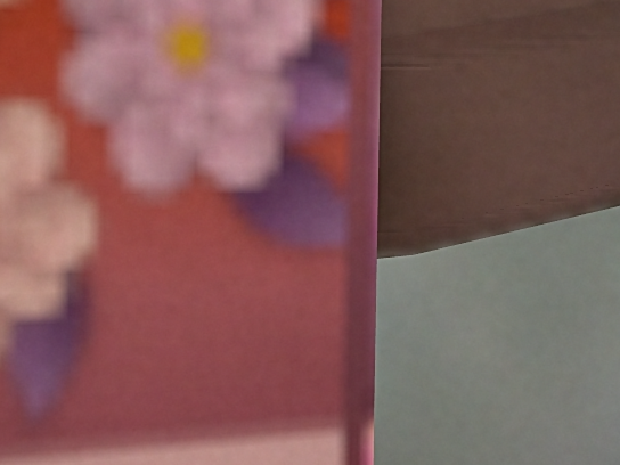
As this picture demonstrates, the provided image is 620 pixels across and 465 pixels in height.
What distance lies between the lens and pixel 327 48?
129 mm

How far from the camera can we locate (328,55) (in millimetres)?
129

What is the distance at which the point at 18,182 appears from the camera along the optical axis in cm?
11.4

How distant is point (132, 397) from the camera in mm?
120

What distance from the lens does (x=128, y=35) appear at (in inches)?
4.64

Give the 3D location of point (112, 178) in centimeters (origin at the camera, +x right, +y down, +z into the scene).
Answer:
(-1.7, -0.5, 11.8)

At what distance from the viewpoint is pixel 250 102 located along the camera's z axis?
12.5 centimetres

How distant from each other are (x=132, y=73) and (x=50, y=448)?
0.03 meters

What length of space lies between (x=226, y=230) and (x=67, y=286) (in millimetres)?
16

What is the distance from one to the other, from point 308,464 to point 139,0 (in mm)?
45

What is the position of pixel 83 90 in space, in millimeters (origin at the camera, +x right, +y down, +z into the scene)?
(-19, -12, 116)

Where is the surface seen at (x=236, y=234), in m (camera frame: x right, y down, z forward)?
(-0.007, 0.000, 0.125)

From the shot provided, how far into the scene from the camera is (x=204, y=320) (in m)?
0.12

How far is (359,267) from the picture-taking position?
0.13 m

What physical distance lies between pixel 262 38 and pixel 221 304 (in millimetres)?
24

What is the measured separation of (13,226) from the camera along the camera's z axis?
11.4 centimetres
